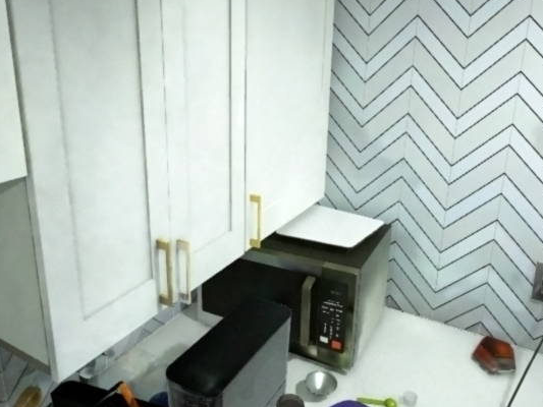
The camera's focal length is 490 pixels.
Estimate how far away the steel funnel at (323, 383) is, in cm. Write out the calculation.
True size ≈ 8.9 cm
Opposite edges: (305, 383), (337, 383)
Apparent size = 337 − 305 = 32 px
Depth = focal length × true size / apparent size = 490 × 8.9 / 32 = 136.3 cm
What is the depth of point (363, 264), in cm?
137.3
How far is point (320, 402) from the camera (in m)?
1.31
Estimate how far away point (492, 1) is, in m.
1.36
